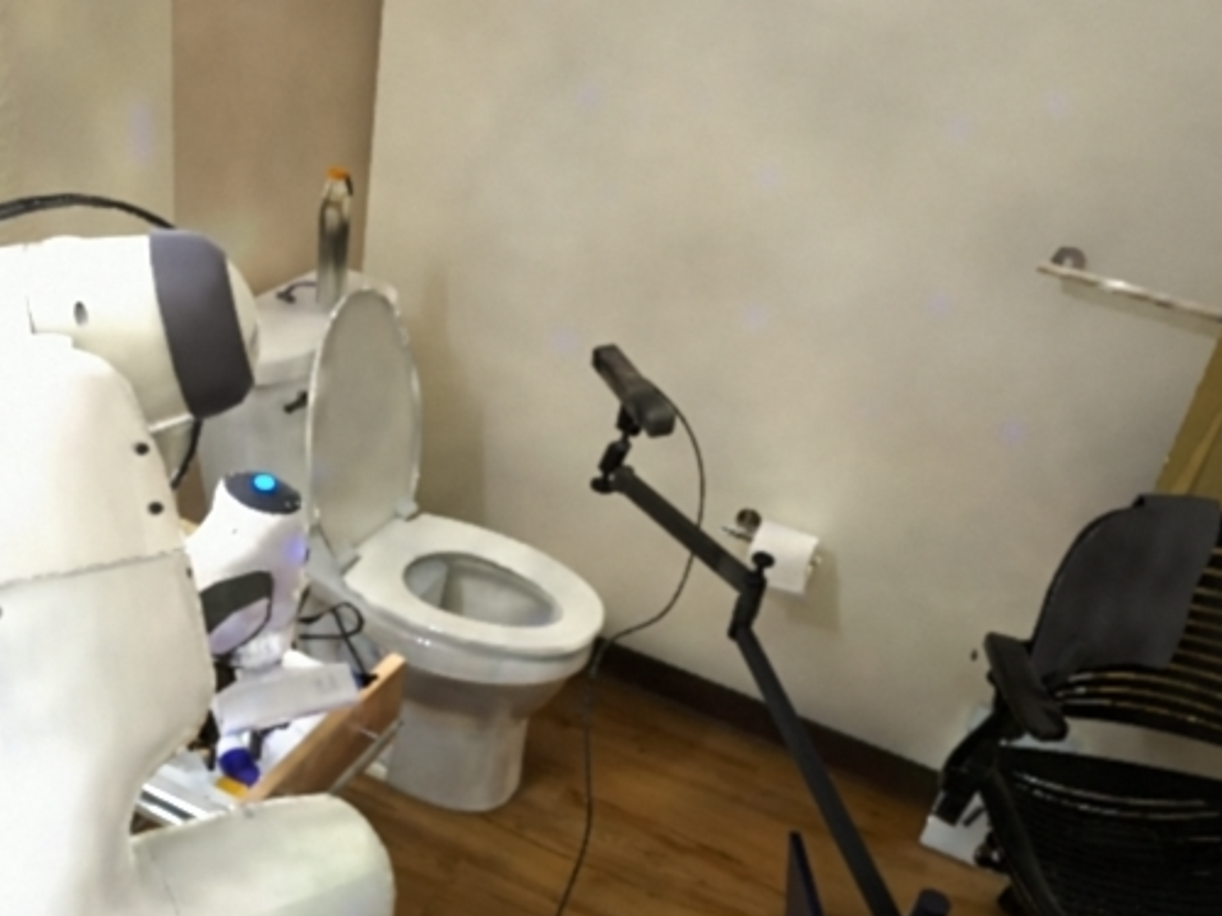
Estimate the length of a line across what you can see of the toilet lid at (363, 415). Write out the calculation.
Actual size ≈ 44.0 cm
Endpoints: (363, 289), (363, 543)
Size in pixels = 543 - 289 = 254 px
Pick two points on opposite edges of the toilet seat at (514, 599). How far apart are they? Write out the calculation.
Actual size ≈ 45.1 cm
Endpoints: (358, 548), (599, 628)
Size in pixels = sqrt((599 - 358)^2 + (628 - 548)^2) = 254 px
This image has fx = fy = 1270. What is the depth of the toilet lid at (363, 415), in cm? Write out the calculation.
Depth = focal length * actual size / size in pixels = 1270 * 44.0 / 254 = 220.0 cm
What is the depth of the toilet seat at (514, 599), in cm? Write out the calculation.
Depth = focal length * actual size / size in pixels = 1270 * 45.1 / 254 = 225.5 cm
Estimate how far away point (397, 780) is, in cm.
238.1
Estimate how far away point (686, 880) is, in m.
2.305
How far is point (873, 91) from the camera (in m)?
1.969
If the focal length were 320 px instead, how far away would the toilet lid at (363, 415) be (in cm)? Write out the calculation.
Depth = focal length * actual size / size in pixels = 320 * 44.0 / 254 = 55.4 cm
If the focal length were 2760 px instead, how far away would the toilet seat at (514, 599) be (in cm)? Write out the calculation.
Depth = focal length * actual size / size in pixels = 2760 * 45.1 / 254 = 490.1 cm
